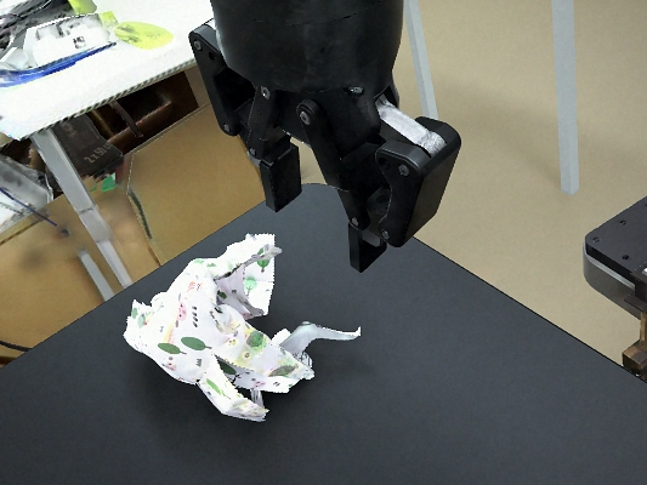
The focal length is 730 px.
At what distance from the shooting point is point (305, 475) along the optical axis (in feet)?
1.711

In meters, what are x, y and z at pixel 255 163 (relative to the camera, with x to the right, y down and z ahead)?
(-0.036, -0.042, 0.383)

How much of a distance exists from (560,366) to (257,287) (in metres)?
0.259

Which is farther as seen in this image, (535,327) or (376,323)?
(376,323)

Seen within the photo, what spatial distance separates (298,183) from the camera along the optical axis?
1.315 feet

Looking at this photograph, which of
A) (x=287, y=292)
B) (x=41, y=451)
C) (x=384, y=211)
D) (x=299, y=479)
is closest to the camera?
(x=384, y=211)

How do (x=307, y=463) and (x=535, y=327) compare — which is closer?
(x=307, y=463)

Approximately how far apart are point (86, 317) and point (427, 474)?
379 mm

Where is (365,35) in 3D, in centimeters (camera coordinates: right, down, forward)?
(1.5, -7.3, 26.0)

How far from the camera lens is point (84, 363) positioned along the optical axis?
26.15 inches

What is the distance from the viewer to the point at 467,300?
0.609 m

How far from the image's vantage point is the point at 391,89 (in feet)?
0.947

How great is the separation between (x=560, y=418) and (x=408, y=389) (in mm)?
110

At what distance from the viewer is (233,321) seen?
0.536 meters

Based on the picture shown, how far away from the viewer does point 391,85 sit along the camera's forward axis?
0.947ft

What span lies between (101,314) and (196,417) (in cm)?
18.3

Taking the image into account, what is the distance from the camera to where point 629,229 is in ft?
2.026
